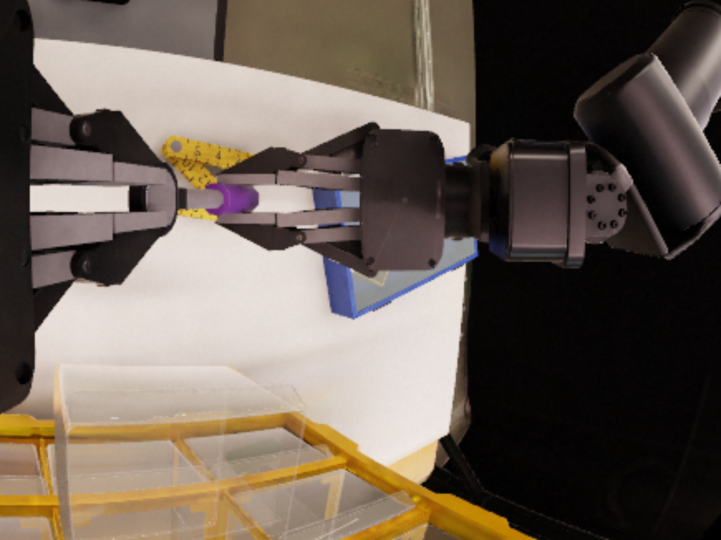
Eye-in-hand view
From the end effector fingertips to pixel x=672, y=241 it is 12.2 in.
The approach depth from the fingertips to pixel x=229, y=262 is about 9.2 in.
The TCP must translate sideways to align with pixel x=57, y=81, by 6.1 in to the left.
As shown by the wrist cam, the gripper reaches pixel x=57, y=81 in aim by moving up.
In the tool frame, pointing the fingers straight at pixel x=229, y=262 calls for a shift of 1.7 in to the left and 2.3 in down.
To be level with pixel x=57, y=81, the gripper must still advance 4.7 in.
